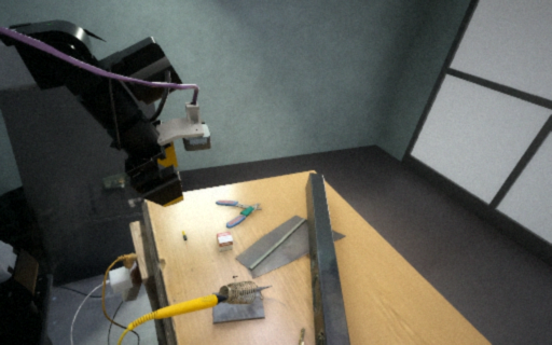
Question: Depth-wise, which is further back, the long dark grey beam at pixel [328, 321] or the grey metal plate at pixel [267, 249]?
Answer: grey metal plate

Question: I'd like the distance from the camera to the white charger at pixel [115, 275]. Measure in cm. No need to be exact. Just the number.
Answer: 78

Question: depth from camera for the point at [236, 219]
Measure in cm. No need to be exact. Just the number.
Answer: 85

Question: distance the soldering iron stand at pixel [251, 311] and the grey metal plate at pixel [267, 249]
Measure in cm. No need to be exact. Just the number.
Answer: 18

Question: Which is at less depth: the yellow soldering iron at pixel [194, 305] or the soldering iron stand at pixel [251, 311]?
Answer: yellow soldering iron

